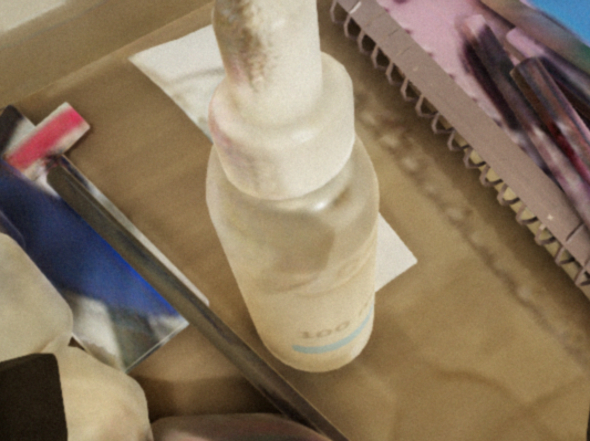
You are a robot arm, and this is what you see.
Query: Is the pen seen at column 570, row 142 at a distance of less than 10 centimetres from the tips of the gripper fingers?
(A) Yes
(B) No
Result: (B)
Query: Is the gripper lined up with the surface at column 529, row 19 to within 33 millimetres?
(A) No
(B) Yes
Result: (A)
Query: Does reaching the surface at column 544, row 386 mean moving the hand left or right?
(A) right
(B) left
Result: (A)
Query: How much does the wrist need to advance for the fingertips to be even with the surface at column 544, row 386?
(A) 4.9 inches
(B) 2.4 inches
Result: (A)
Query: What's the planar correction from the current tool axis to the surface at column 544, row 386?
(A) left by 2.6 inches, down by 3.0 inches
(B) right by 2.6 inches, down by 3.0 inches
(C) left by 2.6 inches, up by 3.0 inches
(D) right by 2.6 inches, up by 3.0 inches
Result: (B)
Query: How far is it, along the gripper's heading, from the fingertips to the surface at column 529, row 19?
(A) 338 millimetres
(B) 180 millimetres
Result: (B)
